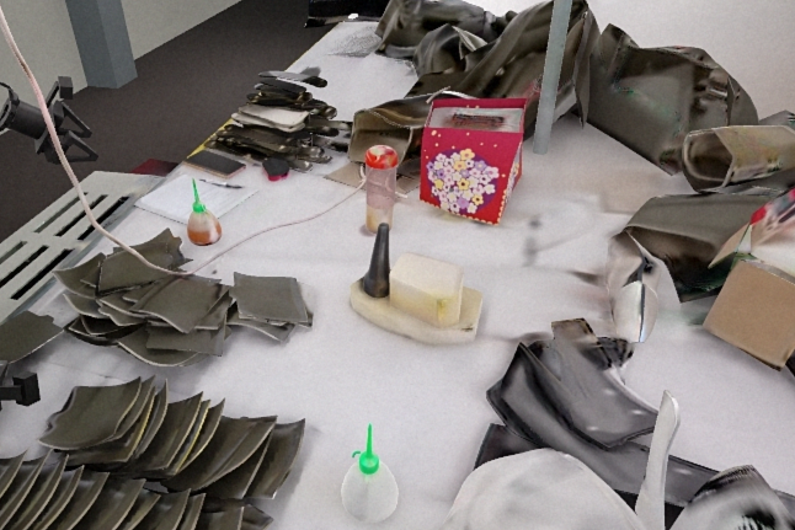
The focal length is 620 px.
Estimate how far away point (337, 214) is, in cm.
141.1
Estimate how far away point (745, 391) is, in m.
0.940
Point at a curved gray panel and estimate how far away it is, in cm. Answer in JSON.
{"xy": [5, 346], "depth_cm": 104.6}
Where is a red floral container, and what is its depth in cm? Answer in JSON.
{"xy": [489, 134], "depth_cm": 126.9}
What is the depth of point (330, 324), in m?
1.103
